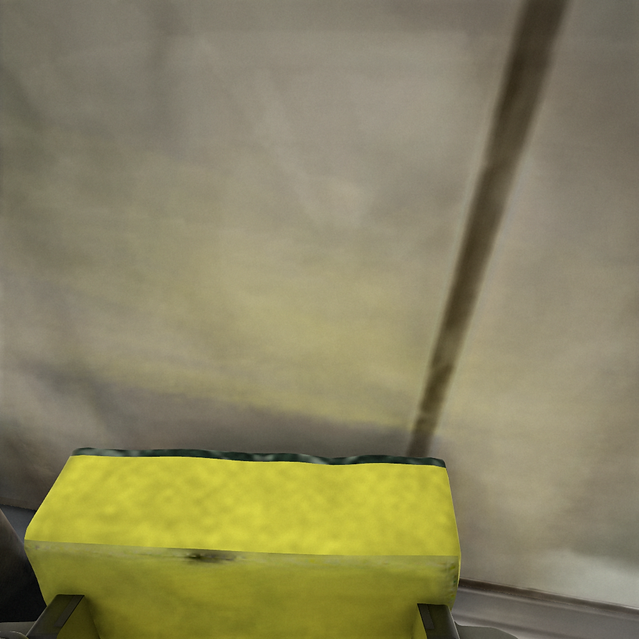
### Roughly how far is the surface at (427, 533) from the surface at (157, 507) in the actual scene (mm)?
52 millimetres

### Compute the norm of the vector from the surface at (53, 624) to the surface at (191, 546). (in mm)
28 millimetres

### distance camera the surface at (274, 541)
(in mm)
118 millimetres

### What depth does the camera see the surface at (276, 621) at (mm)?
128 millimetres

### Distance of the surface at (54, 608) from the lens (mm)?
120 millimetres

### Is the surface at (427, 533) less than 210 millimetres away from where the picture was taken? Write 1 for yes and 0 for no.
1

### Depth reading at the surface at (157, 507) (mm)?
123 millimetres

### Give me the depth of the surface at (53, 624). (in mm)
115 millimetres

